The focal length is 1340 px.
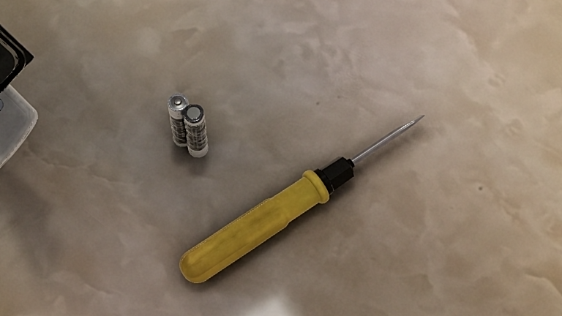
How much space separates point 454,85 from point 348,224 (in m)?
0.10

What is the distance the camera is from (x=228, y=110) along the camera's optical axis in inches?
27.82

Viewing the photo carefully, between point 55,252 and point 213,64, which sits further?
point 213,64

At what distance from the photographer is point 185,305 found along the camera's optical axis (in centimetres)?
66.3

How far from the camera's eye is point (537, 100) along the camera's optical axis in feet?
2.33

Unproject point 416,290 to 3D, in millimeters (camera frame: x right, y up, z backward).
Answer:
(67, -66, -667)

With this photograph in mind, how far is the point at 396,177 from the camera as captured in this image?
691mm

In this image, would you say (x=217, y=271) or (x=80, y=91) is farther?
(x=80, y=91)

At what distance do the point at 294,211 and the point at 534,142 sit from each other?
0.13 metres

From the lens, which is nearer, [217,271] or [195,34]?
[217,271]

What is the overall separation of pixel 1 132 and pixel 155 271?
11.0 cm

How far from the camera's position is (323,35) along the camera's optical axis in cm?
72.5

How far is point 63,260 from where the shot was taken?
2.206ft

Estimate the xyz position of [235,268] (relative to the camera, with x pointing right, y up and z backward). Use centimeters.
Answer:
(-2.3, -5.5, -67.1)

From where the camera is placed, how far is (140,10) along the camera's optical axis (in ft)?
2.40

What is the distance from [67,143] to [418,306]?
7.87 inches

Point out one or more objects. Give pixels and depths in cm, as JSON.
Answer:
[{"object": "battery", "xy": [193, 126], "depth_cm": 66.0}, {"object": "yellow screwdriver", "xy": [252, 225], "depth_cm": 66.2}]

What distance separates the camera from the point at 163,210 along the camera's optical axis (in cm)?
68.4
